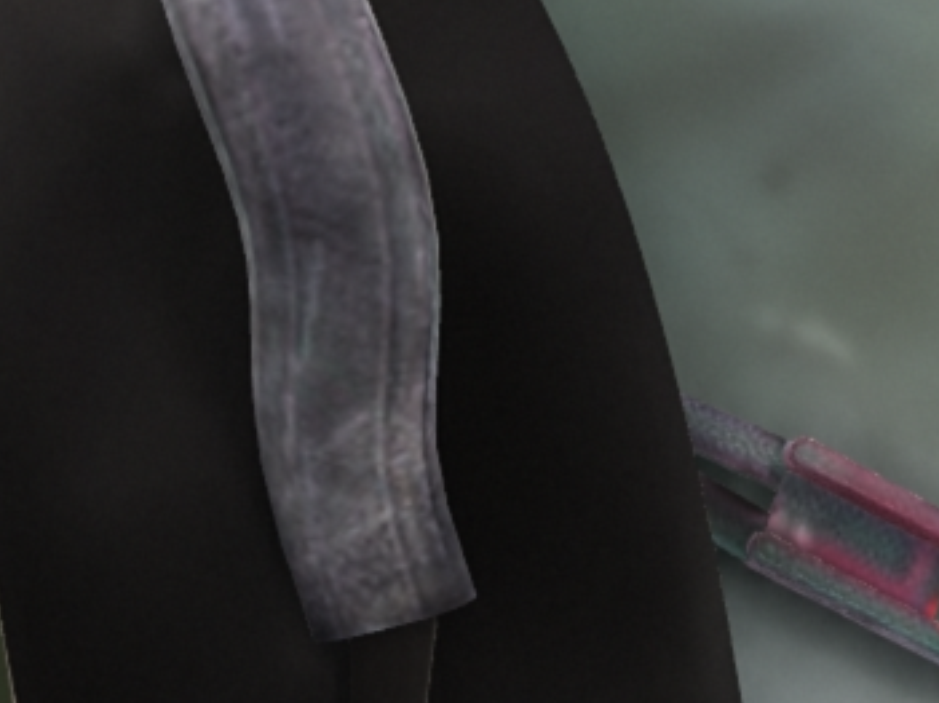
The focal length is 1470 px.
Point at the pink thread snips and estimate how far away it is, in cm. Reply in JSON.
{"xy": [900, 568], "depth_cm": 28.6}
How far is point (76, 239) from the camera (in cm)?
25.0
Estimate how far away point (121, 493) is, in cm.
23.2
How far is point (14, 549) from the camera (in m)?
0.227
